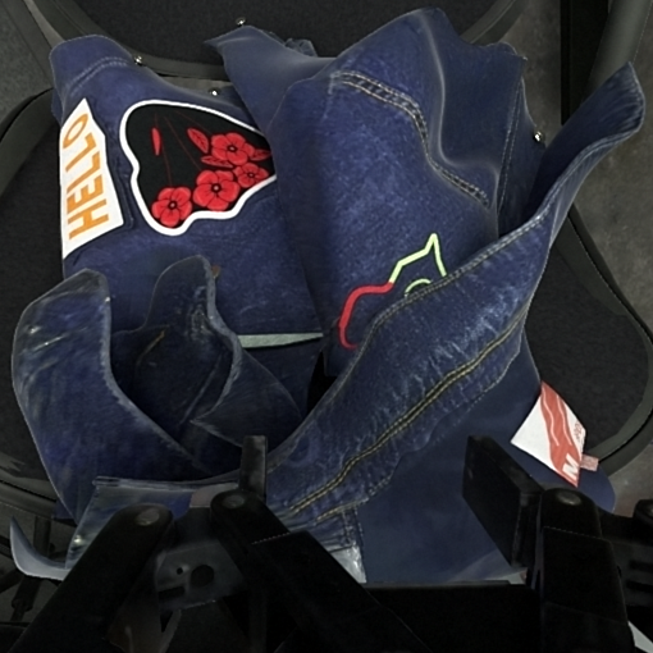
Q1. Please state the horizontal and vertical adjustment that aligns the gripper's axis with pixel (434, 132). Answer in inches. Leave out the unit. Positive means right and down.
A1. 2.5, -4.7

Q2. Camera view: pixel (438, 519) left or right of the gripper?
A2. right

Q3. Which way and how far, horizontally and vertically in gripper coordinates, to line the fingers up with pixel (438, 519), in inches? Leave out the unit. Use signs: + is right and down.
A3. 2.1, 2.7

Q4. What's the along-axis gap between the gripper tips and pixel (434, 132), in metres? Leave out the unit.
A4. 0.167

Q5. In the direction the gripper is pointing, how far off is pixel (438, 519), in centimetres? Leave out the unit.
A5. 7.1

